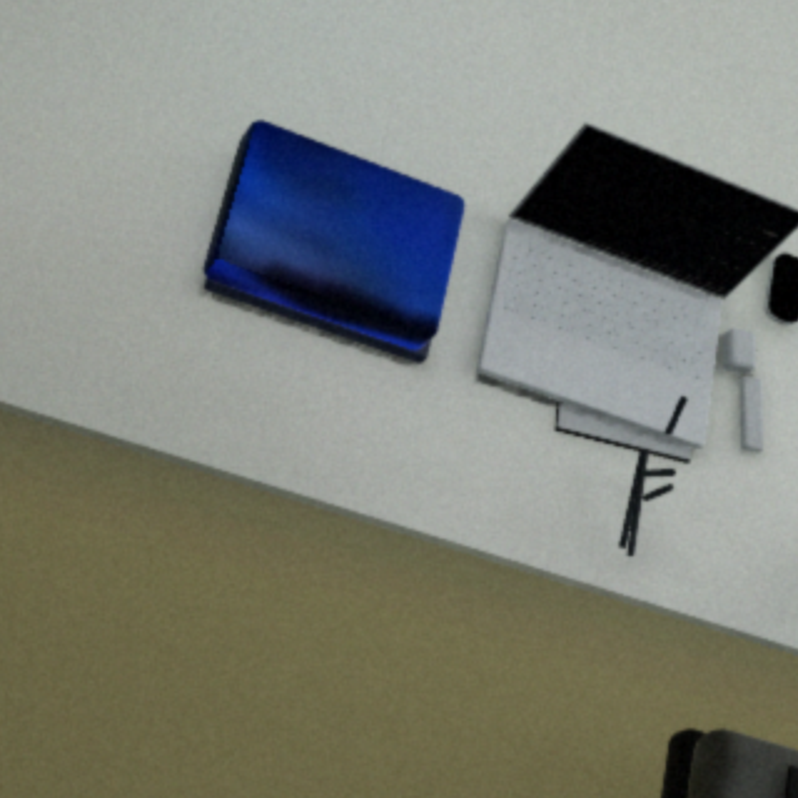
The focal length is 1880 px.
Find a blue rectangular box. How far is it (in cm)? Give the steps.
Location: (357, 215)
Endpoints: (222, 201), (448, 279)
Size in the image = sqrt((448 - 222)^2 + (279 - 201)^2) = 239 px
True size ≈ 27.6 cm
Depth = focal length * true size / size in the image = 1880 * 27.6 / 239 = 217.1 cm
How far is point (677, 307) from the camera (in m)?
2.448
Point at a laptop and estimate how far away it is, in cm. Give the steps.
Location: (706, 220)
Endpoints: (579, 408), (680, 161)
Size in the image = sqrt((680 - 579)^2 + (408 - 161)^2) = 267 px
True size ≈ 33.0 cm
Depth = focal length * true size / size in the image = 1880 * 33.0 / 267 = 232.4 cm
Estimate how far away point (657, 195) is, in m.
2.321
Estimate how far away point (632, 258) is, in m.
2.427
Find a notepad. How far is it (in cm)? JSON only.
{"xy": [574, 415], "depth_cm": 233.2}
